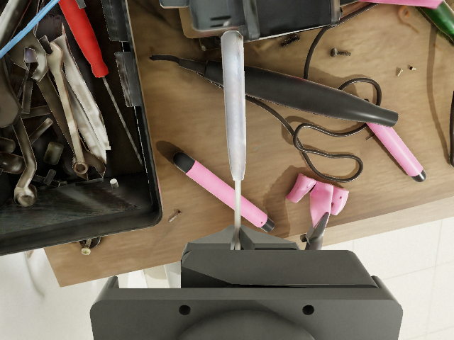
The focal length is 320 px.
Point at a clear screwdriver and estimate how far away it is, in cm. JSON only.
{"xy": [235, 44], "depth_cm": 17.6}
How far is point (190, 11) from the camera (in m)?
0.222
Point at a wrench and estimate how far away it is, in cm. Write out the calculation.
Location: (25, 195)
Edge pixels: (23, 124), (26, 205)
Size in the image = √((26 − 23)² + (205 − 124)²) = 81 px
Actual size ≈ 7.1 cm
Depth = focal length × actual size ÷ size in the image = 320 × 7.1 ÷ 81 = 28.0 cm
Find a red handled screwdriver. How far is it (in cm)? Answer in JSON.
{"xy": [92, 51], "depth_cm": 27.2}
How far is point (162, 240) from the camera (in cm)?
38.9
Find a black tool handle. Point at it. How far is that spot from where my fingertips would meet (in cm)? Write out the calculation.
Where the fingertips would meet: at (236, 233), depth ≈ 21.0 cm
Black tool handle: at (294, 98), depth ≈ 32.6 cm
Forward = object depth − fingertip depth = 32.6 − 21.0 = 11.6 cm
Right of the fingertips ≈ 6.2 cm
Down from the fingertips ≈ -11.4 cm
Straight-line distance = √(forward² + right² + down²) = √(11.6² + 6.2² + (-11.4)²) = 17.4 cm
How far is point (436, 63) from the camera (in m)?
0.385
